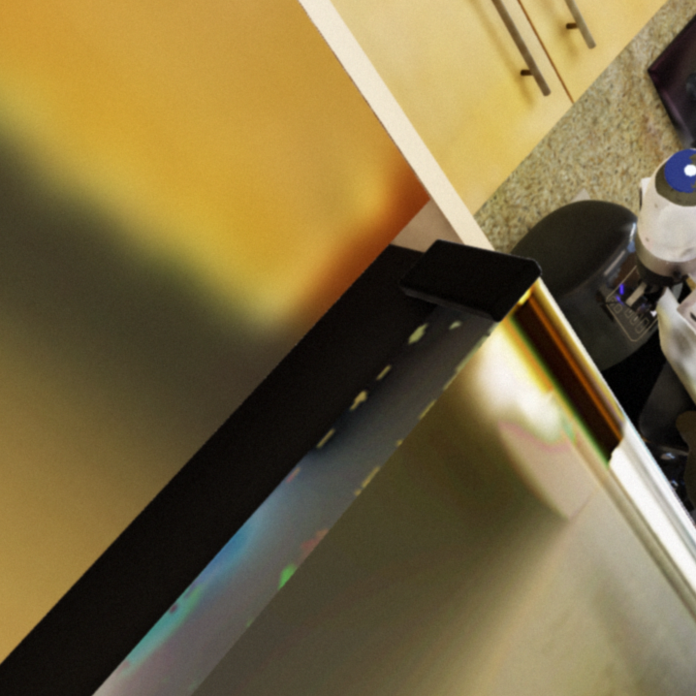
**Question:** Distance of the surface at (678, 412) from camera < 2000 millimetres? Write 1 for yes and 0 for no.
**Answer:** 1

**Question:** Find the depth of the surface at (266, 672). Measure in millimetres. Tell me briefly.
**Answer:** Depth: 558 millimetres.

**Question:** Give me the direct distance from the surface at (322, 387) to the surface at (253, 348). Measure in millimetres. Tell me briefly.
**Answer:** Best guess: 77 millimetres.

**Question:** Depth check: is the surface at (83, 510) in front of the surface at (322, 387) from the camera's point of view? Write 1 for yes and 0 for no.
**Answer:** 1

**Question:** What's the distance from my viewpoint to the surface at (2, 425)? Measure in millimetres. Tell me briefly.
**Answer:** Looks like 543 millimetres.

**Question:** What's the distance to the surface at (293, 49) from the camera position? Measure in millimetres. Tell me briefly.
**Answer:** Somewhere near 584 millimetres.

